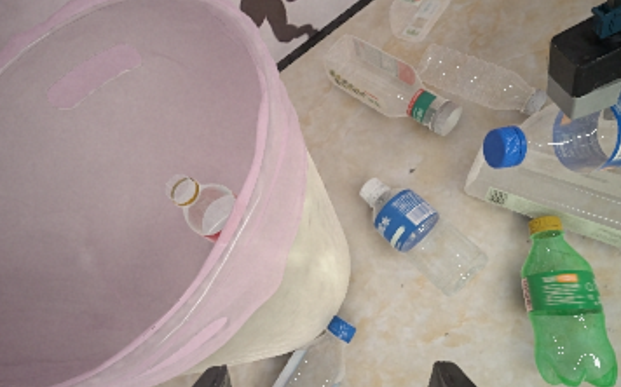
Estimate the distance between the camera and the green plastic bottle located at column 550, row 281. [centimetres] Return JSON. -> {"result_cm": 31.1}
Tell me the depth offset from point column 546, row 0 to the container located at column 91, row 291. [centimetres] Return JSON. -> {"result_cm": -20.1}
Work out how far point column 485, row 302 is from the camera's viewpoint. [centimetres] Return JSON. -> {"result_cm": 36.8}
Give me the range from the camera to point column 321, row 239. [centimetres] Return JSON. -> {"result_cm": 26.5}
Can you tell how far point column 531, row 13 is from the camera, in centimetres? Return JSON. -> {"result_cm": 50.7}
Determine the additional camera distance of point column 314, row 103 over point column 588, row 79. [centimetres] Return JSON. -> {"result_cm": 35.8}
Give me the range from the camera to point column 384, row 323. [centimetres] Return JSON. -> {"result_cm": 38.9}
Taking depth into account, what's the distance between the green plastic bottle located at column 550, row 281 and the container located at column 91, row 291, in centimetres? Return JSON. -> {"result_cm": 41.8}
